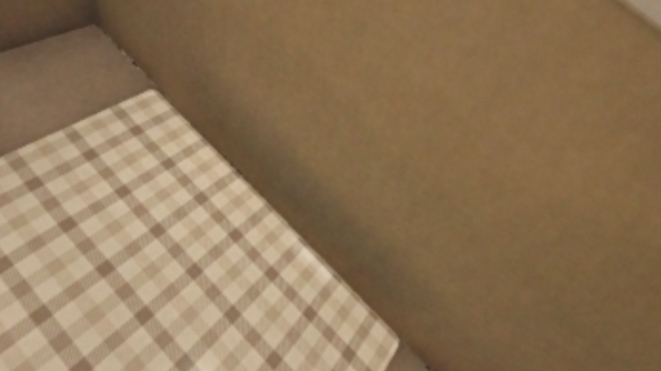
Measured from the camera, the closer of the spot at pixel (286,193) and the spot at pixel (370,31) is the spot at pixel (370,31).
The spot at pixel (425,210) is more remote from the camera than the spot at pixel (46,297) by 2.5 cm.
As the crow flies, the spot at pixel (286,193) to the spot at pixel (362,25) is 6.3 cm.
